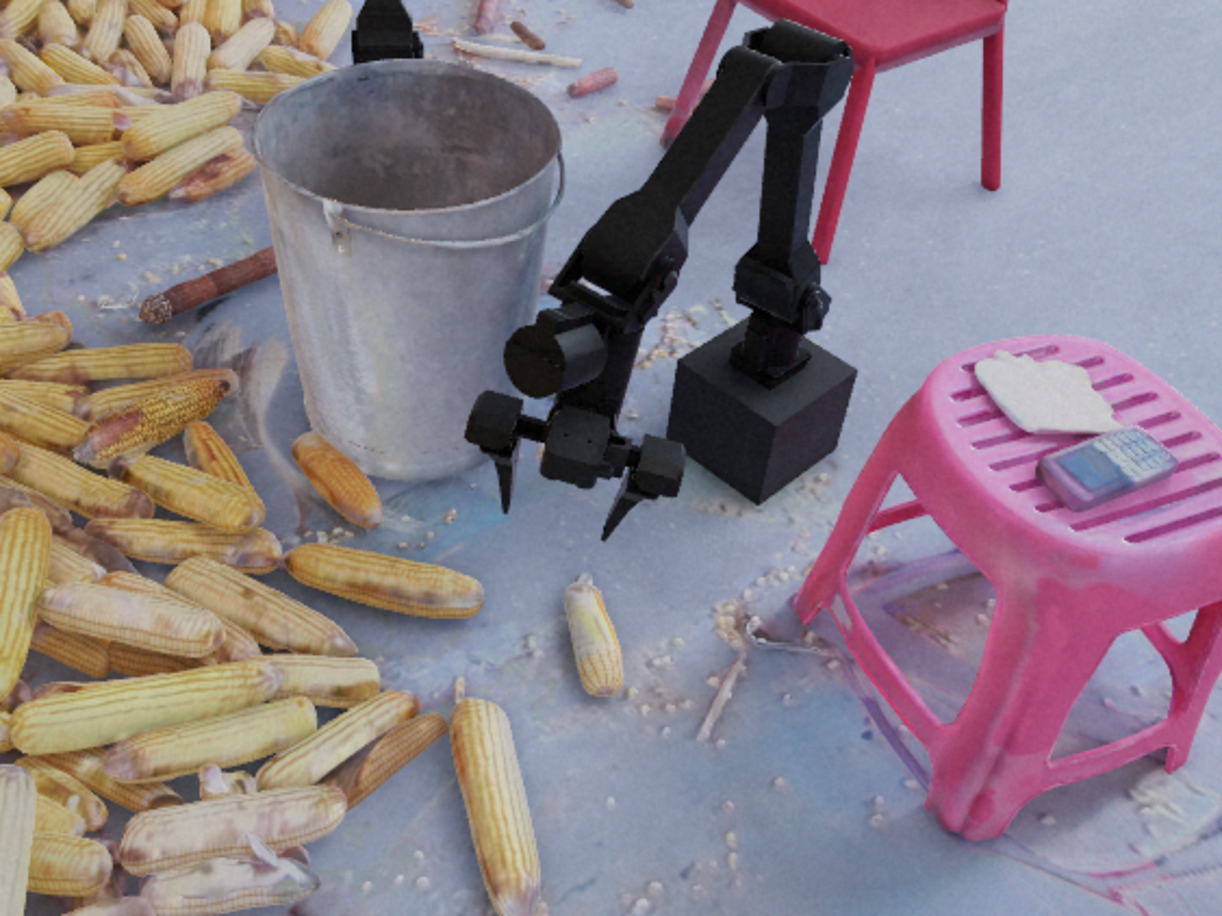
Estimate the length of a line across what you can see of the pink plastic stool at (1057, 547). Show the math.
Physical size ≈ 43.1 cm
Endpoints: (925, 807), (1149, 369)
Size in pixels = √((1149 - 925)² + (807 - 369)²) = 492 px
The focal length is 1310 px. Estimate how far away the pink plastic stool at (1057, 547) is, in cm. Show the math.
Depth = focal length × physical size / size in pixels = 1310 × 43.1 / 492 = 114.8 cm
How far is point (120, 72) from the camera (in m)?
1.98
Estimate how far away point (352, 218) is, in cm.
120.0
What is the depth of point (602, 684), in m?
1.22
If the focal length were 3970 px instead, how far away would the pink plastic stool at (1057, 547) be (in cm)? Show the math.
Depth = focal length × physical size / size in pixels = 3970 × 43.1 / 492 = 347.8 cm
